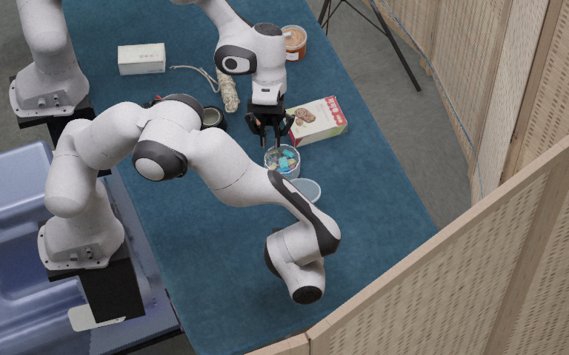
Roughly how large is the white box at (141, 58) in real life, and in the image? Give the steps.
True span ≈ 13.6 cm
Opposite edges: (117, 60), (165, 57)
Span in the image = √((165 - 117)² + (60 - 57)²) = 48 px
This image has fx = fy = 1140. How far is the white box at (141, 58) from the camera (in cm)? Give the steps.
Depth = focal length × true span / span in the image = 1140 × 13.6 / 48 = 323.0 cm
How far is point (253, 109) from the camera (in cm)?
286.8
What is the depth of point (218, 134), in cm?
242.2
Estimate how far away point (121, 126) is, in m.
2.44
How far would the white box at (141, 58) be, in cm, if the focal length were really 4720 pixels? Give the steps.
Depth = focal length × true span / span in the image = 4720 × 13.6 / 48 = 1337.3 cm
